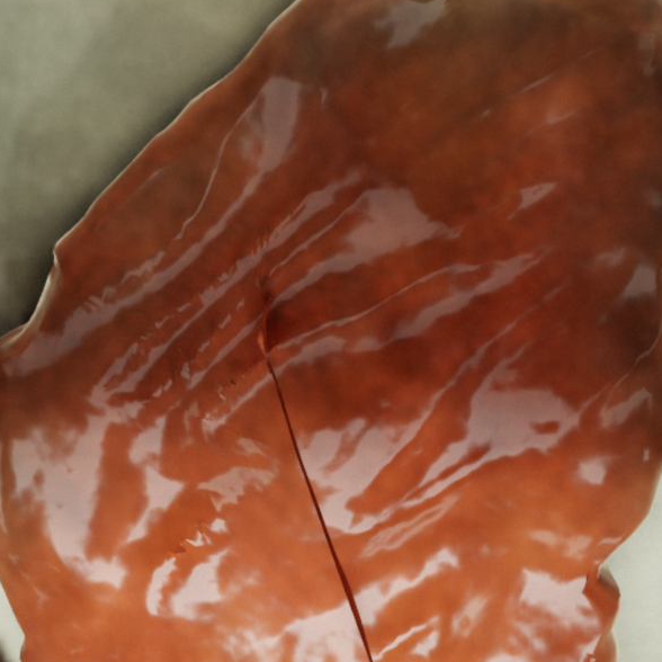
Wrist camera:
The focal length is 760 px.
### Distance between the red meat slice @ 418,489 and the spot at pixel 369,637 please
0.016 m

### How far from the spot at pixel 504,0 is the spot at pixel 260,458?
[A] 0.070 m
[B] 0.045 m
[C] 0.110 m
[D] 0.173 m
[B] 0.045 m

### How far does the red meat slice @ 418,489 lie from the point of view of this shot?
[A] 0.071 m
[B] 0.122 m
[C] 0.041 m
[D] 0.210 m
[A] 0.071 m

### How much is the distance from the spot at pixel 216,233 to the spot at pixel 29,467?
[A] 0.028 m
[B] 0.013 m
[A] 0.028 m

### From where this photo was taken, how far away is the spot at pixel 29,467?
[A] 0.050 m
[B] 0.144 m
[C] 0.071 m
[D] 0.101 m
[C] 0.071 m

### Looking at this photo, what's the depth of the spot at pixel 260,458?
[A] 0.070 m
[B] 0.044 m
[A] 0.070 m

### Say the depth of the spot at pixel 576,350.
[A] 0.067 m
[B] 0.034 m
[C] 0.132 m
[A] 0.067 m

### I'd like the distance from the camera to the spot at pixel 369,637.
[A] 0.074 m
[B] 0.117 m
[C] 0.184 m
[A] 0.074 m

